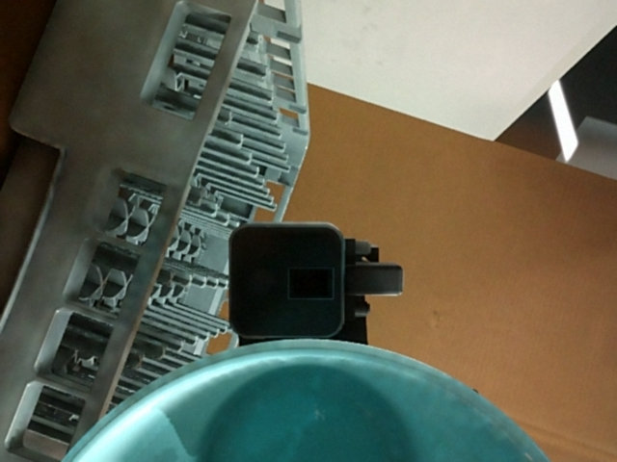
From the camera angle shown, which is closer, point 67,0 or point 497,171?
point 67,0

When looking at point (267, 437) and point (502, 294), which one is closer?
point (267, 437)

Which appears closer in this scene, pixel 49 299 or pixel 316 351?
pixel 316 351

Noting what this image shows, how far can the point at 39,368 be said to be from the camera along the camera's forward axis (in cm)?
29.1

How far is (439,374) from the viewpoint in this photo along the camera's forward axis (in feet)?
0.234

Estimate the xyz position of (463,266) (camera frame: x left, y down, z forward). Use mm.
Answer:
(-233, 53, 872)

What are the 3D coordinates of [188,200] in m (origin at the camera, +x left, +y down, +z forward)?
(0.073, -0.019, 0.353)

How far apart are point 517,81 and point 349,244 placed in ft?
1.865

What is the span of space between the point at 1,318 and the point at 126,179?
0.109 meters

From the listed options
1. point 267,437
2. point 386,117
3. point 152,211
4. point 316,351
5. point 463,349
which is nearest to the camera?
point 316,351

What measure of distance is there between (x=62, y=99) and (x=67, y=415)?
0.922 feet

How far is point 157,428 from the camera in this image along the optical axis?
3.79 inches

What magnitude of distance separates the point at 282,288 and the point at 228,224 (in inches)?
12.37

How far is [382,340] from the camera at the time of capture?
0.853 m

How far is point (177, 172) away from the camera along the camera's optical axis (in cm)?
29.8

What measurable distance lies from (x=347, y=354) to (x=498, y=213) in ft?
2.841

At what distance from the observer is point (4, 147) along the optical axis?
0.308m

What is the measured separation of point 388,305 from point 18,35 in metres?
0.665

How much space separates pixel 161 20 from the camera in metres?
0.307

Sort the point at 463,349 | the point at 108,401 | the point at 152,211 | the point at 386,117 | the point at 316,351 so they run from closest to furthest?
the point at 316,351, the point at 108,401, the point at 152,211, the point at 463,349, the point at 386,117

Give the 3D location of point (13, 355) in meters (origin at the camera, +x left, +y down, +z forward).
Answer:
(0.148, 0.062, 0.289)

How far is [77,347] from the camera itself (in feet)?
1.130

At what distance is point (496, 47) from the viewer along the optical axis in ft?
2.104
